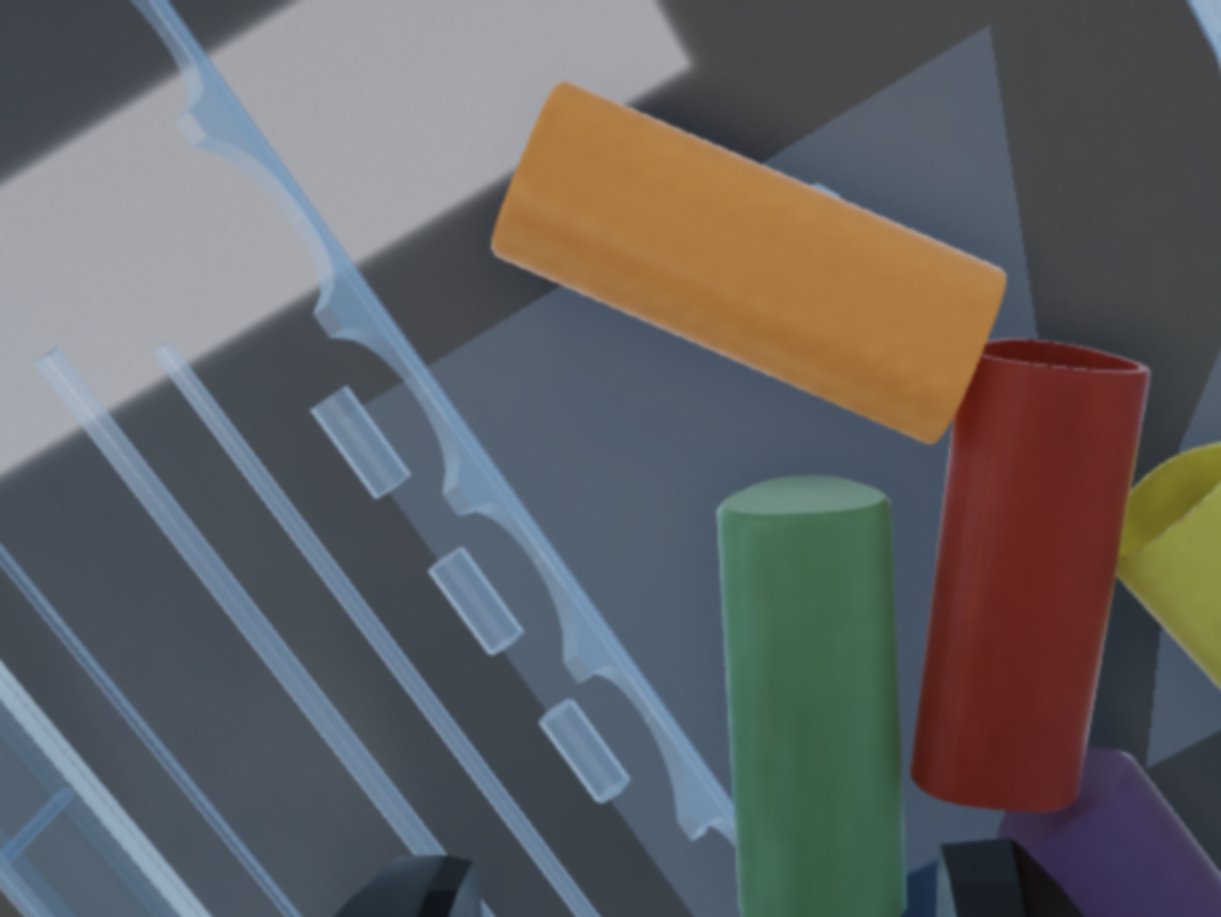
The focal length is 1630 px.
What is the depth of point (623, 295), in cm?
10.6
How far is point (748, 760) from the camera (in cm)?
11.8
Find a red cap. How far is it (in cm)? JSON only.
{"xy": [1035, 448], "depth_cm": 10.9}
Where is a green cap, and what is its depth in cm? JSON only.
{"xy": [850, 800], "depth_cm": 11.8}
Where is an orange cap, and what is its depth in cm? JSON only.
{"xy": [629, 215], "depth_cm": 10.4}
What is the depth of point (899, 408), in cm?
10.8
